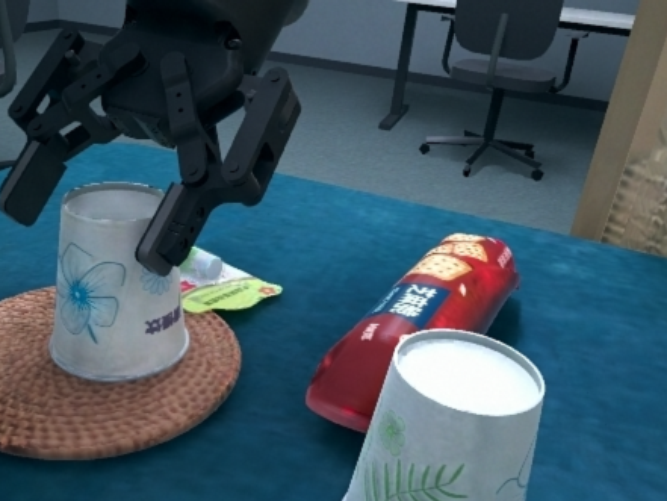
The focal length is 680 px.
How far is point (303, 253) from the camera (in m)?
0.513
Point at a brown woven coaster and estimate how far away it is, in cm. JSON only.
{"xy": [6, 339], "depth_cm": 36.0}
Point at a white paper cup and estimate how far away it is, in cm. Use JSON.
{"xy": [452, 441], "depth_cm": 22.2}
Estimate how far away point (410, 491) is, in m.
0.234
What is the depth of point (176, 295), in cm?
34.4
